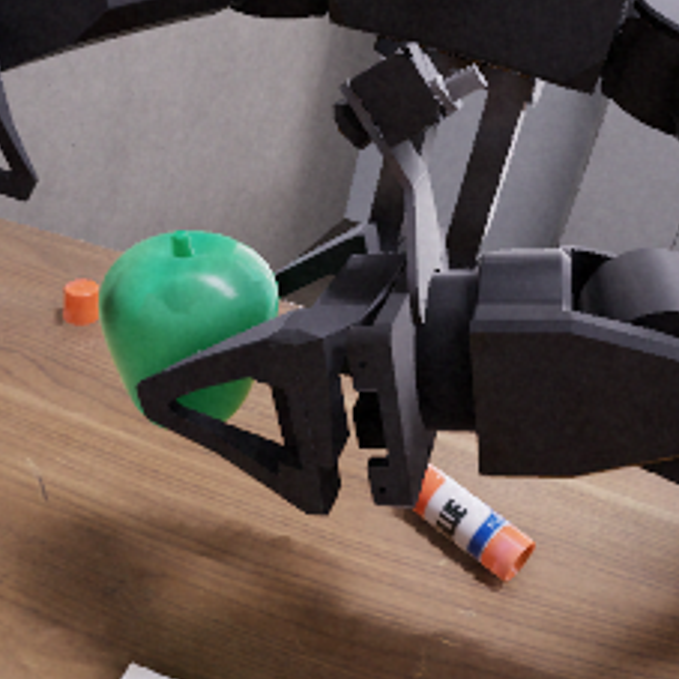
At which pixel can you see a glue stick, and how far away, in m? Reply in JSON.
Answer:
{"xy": [462, 512], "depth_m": 0.363}

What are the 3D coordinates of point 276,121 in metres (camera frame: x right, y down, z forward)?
(-0.198, -0.674, 2.117)

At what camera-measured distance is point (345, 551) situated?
0.36 m

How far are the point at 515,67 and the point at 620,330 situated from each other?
47.0 cm

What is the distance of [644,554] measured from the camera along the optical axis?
39.1 cm

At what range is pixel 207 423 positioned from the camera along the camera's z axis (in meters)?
0.24

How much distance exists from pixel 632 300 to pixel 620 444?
4.5 cm

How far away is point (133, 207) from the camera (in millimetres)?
1507

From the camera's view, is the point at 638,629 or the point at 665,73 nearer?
the point at 638,629

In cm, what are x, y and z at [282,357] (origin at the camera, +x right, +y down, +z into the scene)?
(-1.6, 0.5, 20.1)

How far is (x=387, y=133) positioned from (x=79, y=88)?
45.36 inches

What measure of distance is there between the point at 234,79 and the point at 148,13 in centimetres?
123.4

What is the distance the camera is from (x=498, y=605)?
0.34m

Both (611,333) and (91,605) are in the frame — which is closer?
(611,333)

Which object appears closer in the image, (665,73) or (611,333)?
(611,333)

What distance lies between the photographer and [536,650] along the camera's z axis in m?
0.32

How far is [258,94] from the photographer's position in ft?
6.30

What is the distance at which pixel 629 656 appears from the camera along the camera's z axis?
32.0 cm
